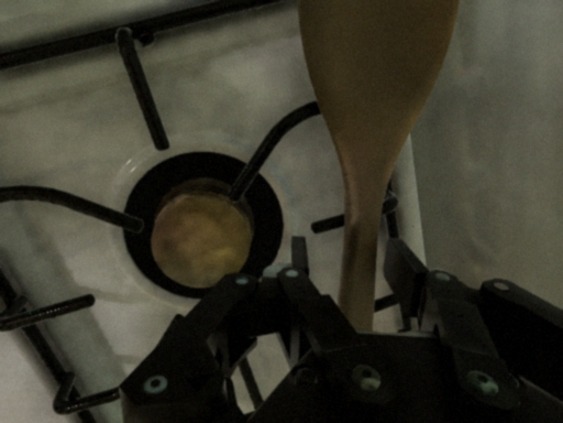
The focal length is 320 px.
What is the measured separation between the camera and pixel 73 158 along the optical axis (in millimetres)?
185

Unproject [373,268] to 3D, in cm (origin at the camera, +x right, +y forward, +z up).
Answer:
(4.8, 16.8, -3.0)

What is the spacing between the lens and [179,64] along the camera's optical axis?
179 mm

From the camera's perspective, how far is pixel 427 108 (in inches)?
9.83

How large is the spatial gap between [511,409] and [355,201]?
10.1 cm

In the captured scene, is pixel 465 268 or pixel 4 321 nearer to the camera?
pixel 4 321

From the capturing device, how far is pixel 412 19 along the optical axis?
0.455 feet

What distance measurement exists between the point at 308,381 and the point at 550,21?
18.1 centimetres

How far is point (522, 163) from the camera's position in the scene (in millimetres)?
181

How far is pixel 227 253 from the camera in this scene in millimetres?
200

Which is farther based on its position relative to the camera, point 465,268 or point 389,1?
point 465,268

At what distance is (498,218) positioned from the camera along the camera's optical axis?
21.3 centimetres

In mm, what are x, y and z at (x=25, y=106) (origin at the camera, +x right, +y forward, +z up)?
(-137, 172, 56)

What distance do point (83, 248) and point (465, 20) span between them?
267 mm

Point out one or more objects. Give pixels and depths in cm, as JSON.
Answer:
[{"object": "stove grate", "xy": [144, 34], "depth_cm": 15.0}]

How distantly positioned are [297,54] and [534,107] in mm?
128

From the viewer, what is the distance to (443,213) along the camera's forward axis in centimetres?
27.3

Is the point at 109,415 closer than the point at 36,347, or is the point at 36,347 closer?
the point at 36,347
